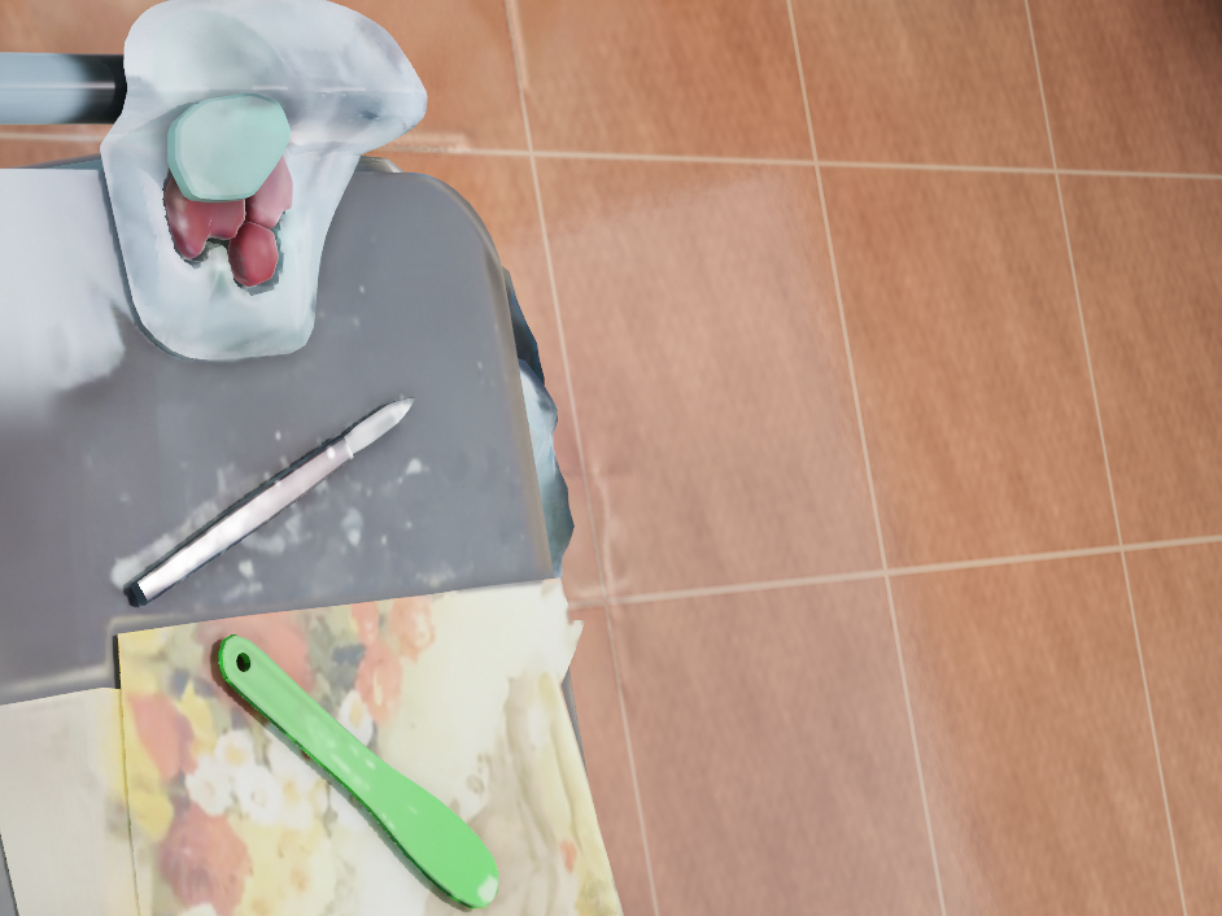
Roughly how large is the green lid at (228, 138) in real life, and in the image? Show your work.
True size ≈ 4.1 cm
Endpoints: (228, 96), (228, 201)
Size in the image = 201 − 96 = 105 px
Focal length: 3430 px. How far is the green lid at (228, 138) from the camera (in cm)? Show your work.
Distance = focal length × true size ÷ size in the image = 3430 × 4.1 ÷ 105 = 133.9 cm
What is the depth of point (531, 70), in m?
2.89
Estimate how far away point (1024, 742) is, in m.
3.23
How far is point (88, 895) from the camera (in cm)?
125.6
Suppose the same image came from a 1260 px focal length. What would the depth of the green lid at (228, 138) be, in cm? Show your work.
Distance = focal length × true size ÷ size in the image = 1260 × 4.1 ÷ 105 = 49.2 cm
